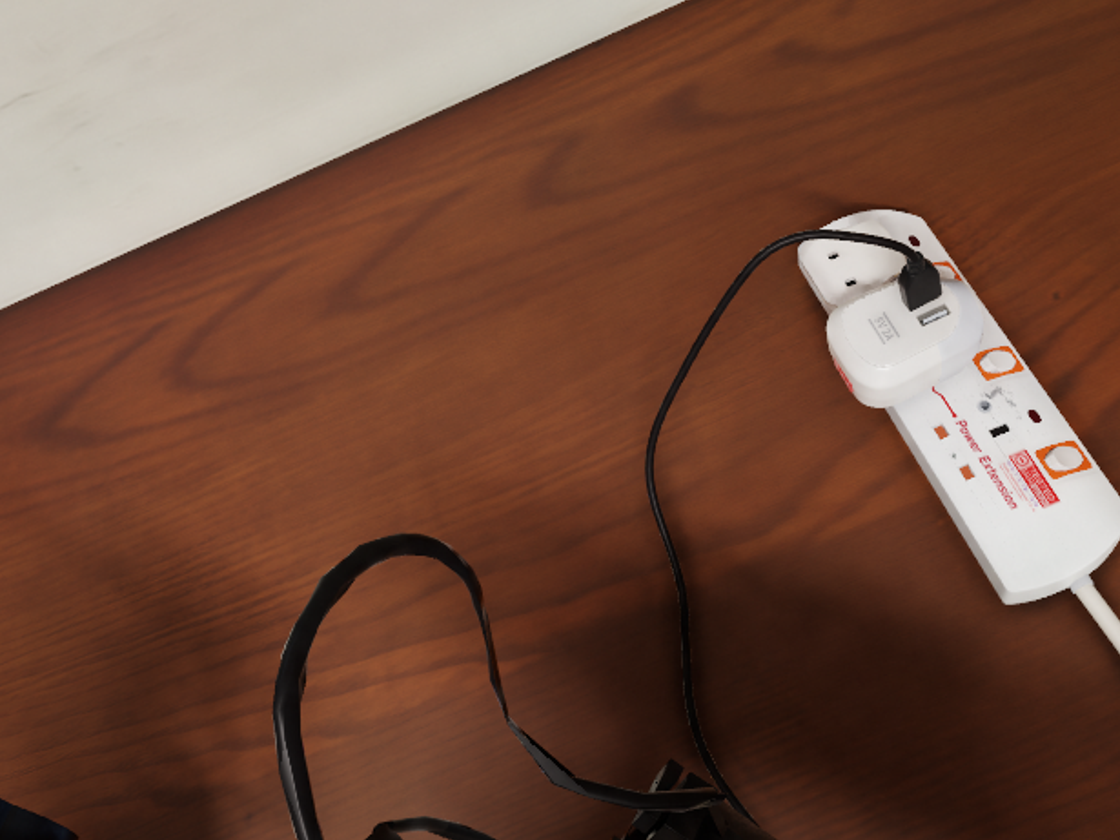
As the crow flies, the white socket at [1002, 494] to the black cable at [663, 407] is 6 inches.
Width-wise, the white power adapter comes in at 3 inches.
